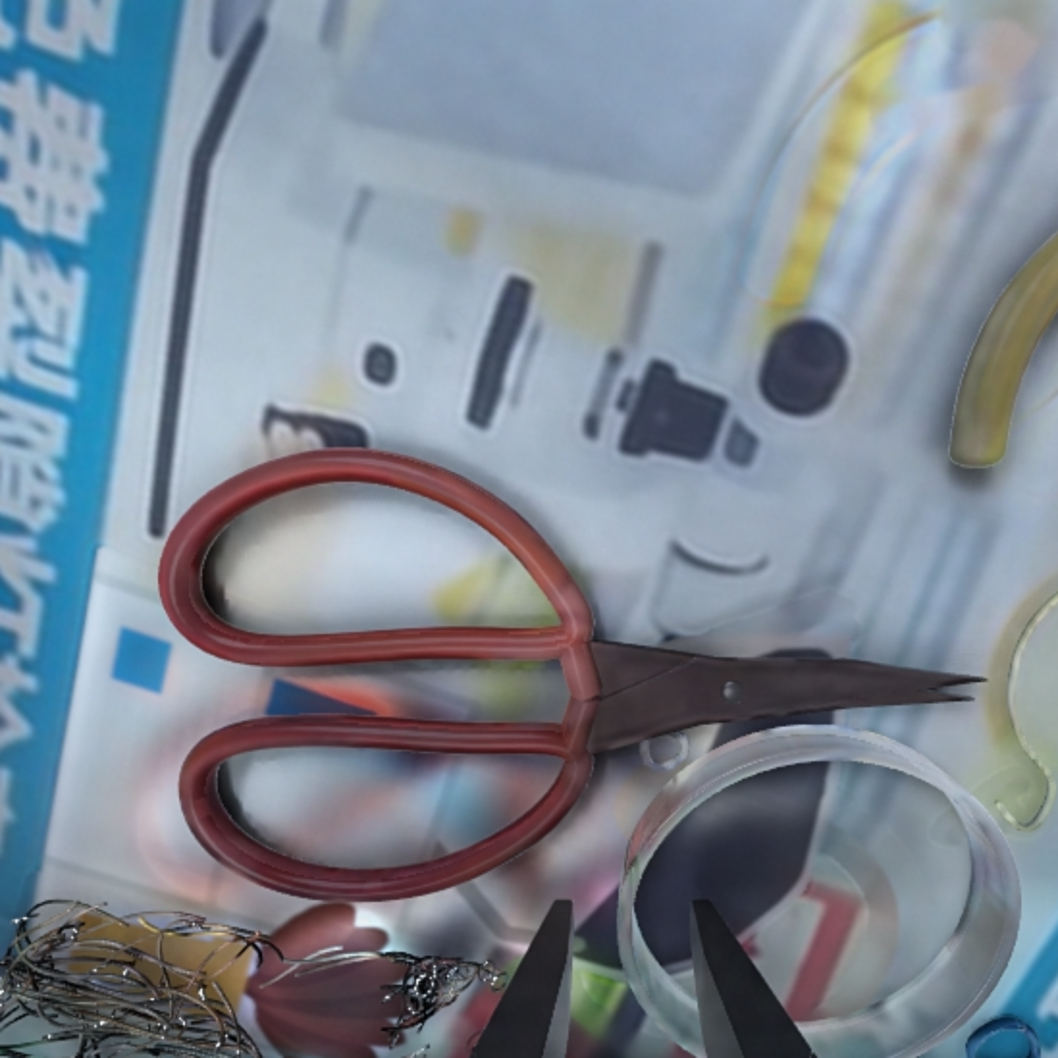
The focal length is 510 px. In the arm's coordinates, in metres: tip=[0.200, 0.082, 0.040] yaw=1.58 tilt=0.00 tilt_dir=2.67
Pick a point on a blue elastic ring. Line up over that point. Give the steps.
Blue elastic ring: at (1033, 1055)
Where the gripper would land: (630, 890)
Error right in the picture: about 0.103 m
Error up in the picture: about -0.048 m
Picture right, in the arm's axes = (cos(yaw), sin(yaw)) = (cos(1.58), sin(1.58)) = (-0.009, 1.000)
Picture up, in the arm's axes = (-sin(yaw), cos(yaw)) = (-1.000, -0.009)
Move = error right * picture right + error up * picture up = 0.103 * (-0.009, 1.000) + (-0.048) * (-1.000, -0.009) = (0.047, 0.103) m
New position = tip + move = (0.200, 0.082) + (0.047, 0.103) = (0.247, 0.185) m
Distance to move = sqrt(0.047^2 + 0.103^2) = 0.113 m
Already lined up (within 0.02 m)? 0.113 >= 0.02, so no
